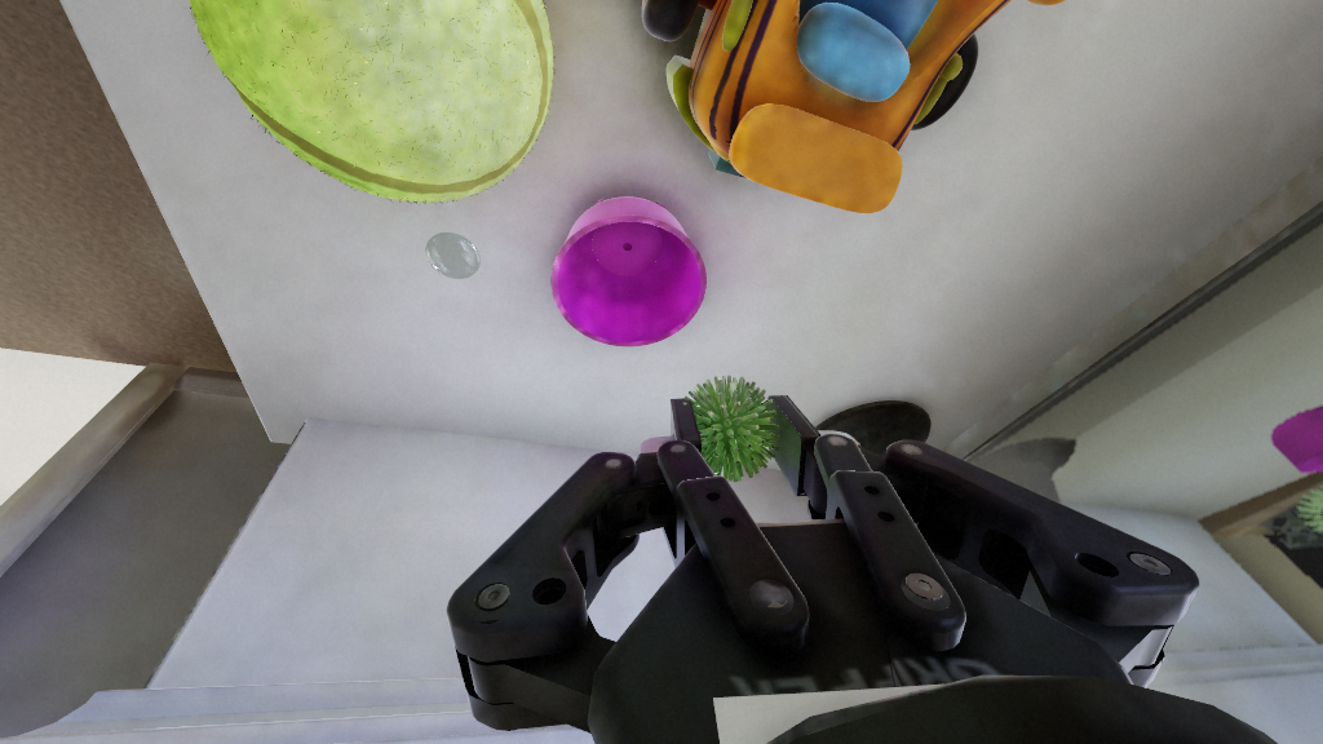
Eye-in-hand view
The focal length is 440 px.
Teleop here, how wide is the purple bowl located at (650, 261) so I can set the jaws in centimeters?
5.8 cm
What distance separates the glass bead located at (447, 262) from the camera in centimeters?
17.8 cm
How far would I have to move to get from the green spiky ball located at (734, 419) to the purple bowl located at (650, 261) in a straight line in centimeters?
8.4 cm
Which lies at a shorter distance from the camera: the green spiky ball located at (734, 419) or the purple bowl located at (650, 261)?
The green spiky ball
